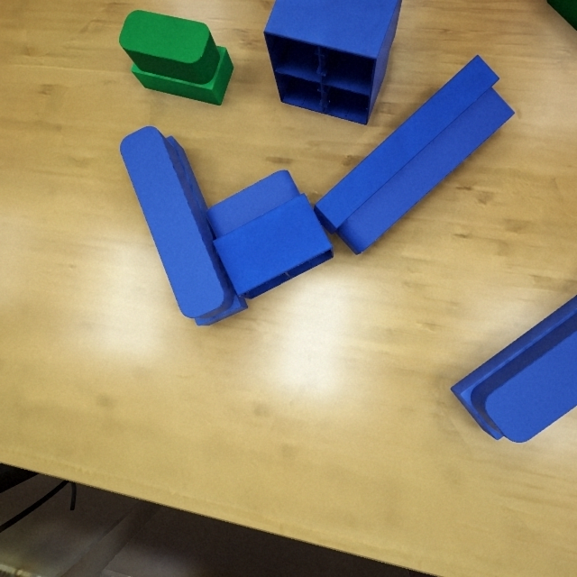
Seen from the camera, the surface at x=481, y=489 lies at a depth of 22 cm.
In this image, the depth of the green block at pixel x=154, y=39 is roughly 23 cm.
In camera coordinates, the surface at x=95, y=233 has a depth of 27 cm.
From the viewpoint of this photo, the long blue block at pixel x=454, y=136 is 21 cm away.
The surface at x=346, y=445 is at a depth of 23 cm.
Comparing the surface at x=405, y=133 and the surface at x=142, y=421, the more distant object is the surface at x=142, y=421.
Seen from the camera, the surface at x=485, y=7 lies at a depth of 24 cm.
